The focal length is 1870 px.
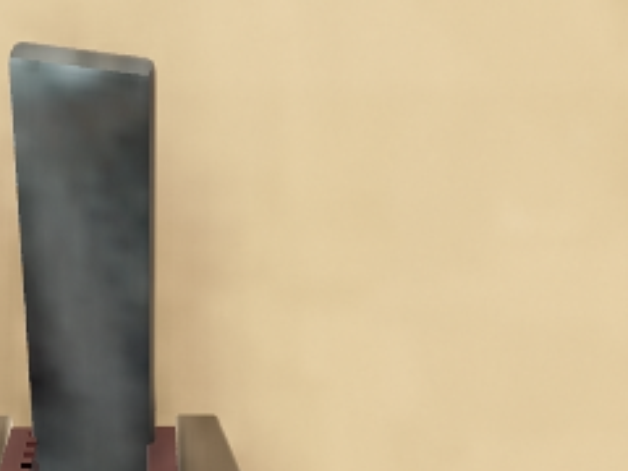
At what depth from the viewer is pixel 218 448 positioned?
0.188 meters

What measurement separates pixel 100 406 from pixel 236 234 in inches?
1.58

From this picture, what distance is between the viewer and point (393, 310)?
23.0 cm

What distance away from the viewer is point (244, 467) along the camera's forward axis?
24.0 centimetres

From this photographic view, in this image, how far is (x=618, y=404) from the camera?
0.786 ft

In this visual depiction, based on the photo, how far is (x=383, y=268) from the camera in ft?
0.744

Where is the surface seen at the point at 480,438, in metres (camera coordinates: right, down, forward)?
(0.021, 0.026, 0.241)

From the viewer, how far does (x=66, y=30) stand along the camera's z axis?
0.208 meters

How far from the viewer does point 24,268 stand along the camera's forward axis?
17.7cm

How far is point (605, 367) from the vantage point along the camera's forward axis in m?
0.237

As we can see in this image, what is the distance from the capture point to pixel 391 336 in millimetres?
232

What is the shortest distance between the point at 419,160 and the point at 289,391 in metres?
0.036

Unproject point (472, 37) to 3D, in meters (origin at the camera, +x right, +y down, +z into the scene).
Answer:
(0.018, -0.022, 0.212)

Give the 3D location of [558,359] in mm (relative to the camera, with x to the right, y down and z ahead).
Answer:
(30, 15, 236)
